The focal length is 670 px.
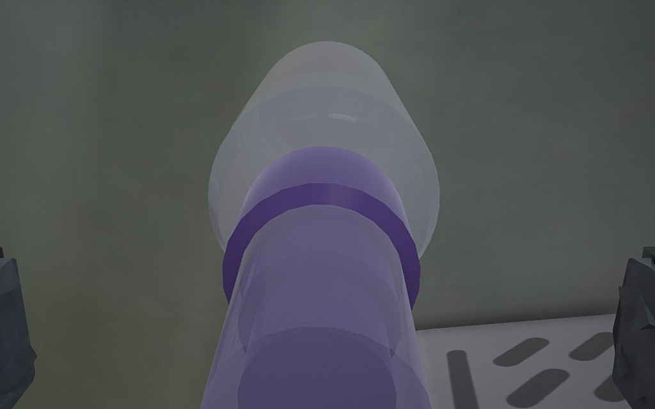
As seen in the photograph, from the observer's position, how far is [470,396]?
0.548ft

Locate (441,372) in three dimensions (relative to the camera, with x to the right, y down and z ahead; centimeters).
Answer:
(3.1, 4.6, 18.1)

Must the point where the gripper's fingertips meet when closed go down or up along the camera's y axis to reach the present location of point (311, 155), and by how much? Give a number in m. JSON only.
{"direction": "up", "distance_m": 0.019}

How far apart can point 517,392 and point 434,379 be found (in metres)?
0.022

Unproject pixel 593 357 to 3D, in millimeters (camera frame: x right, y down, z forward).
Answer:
(72, 42, 181)

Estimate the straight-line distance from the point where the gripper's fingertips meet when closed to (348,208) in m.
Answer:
0.013

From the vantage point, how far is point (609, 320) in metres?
0.204

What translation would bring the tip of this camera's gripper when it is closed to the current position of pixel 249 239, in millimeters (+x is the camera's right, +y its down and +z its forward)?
(-8, -8, 5)

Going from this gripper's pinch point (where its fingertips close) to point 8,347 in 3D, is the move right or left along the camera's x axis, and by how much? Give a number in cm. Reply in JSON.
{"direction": "left", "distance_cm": 3.2}

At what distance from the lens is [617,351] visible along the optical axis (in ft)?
0.239

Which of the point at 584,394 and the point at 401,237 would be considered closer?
the point at 401,237

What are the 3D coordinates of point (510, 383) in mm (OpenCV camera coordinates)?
(47, 46, 171)

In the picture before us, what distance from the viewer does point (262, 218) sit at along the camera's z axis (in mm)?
77

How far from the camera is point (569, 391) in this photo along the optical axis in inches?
6.50

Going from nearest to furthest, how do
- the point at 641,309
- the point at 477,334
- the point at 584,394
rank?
the point at 641,309, the point at 584,394, the point at 477,334

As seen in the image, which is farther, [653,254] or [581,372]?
[581,372]

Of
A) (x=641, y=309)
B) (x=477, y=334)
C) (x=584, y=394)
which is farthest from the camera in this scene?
(x=477, y=334)

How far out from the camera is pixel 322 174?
80 mm

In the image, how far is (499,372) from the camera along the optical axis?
17.8cm

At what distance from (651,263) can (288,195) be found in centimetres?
3.9

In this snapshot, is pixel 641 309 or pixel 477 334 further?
pixel 477 334

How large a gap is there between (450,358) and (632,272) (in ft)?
0.412

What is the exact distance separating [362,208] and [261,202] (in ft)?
0.038

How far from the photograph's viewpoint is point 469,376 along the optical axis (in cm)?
17.7

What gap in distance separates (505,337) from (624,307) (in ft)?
0.442

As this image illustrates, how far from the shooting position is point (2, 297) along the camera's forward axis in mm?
67

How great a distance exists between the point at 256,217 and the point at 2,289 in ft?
0.090
